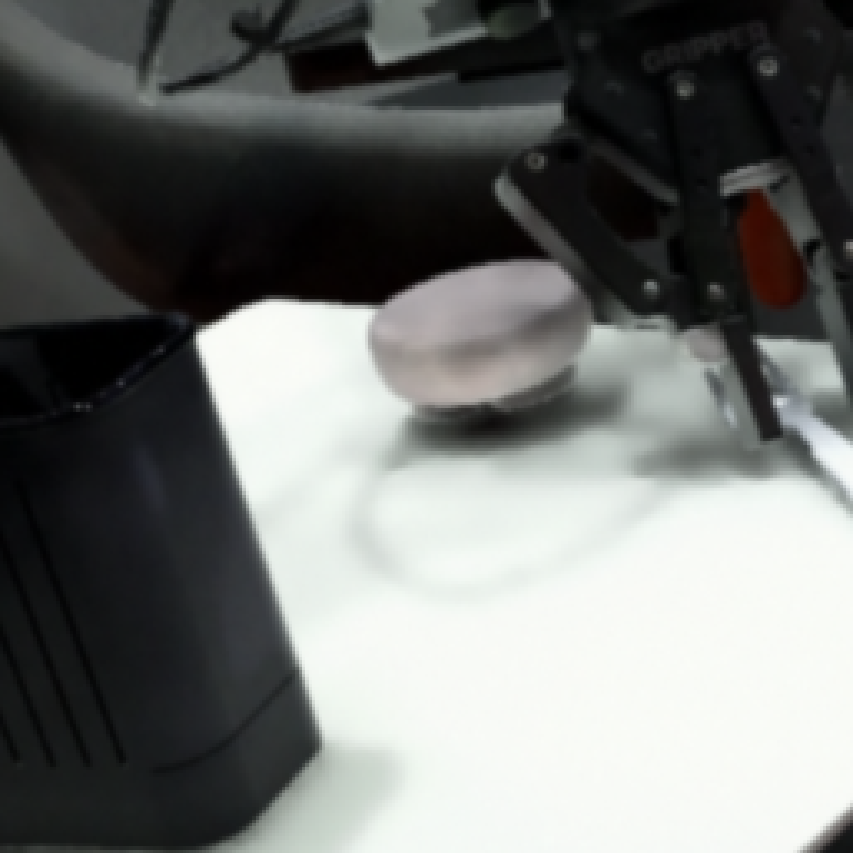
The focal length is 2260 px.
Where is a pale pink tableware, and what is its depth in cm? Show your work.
Pixel: (492, 333)
Endpoints: (372, 361), (593, 318)
Size in the image = sqrt((593 - 372)^2 + (361 - 318)^2) = 225 px
Real size: about 7.3 cm
Distance from the camera = focal length * real size / size in the image = 2260 * 7.3 / 225 = 73.3 cm
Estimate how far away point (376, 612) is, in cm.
62.6
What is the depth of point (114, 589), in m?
0.49
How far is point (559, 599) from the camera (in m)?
0.61
